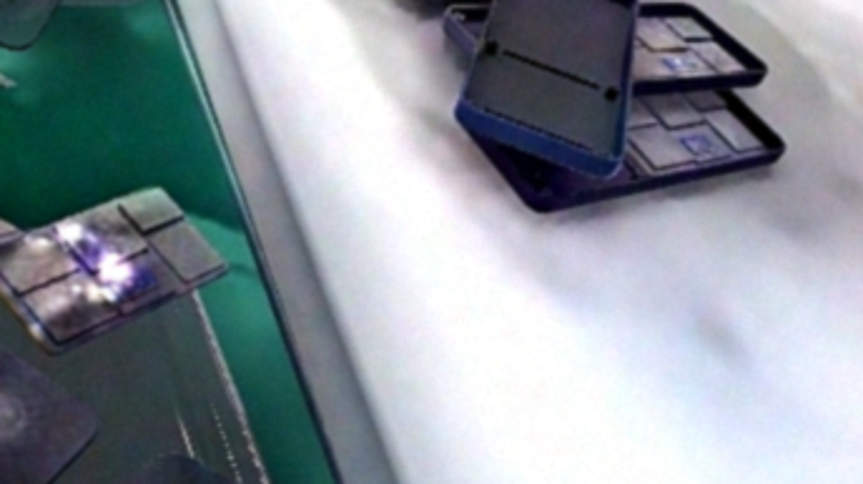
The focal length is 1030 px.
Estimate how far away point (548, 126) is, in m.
0.32
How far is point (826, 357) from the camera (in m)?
0.32
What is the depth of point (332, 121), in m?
0.32
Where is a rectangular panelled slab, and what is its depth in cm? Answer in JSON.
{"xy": [136, 254], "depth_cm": 31.5}
